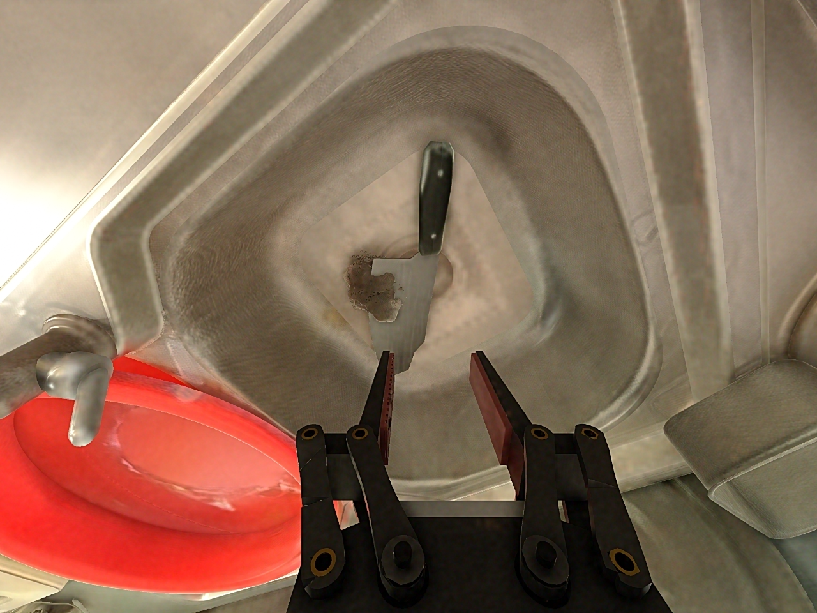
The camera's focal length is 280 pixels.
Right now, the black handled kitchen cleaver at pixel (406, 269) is 17.0 centimetres from the gripper tips.
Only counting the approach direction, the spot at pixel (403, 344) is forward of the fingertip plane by 19.3 centimetres.
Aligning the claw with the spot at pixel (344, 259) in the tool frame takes 9.4 centimetres left and 4.4 centimetres up.
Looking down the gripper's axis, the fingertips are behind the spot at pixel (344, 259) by 17.8 centimetres.
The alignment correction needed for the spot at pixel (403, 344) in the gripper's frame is 2.3 centimetres left and 7.7 centimetres down.
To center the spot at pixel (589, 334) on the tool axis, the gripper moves 18.9 centimetres right and 3.2 centimetres down.
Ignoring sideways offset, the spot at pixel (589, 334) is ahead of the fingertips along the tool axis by 12.6 centimetres.
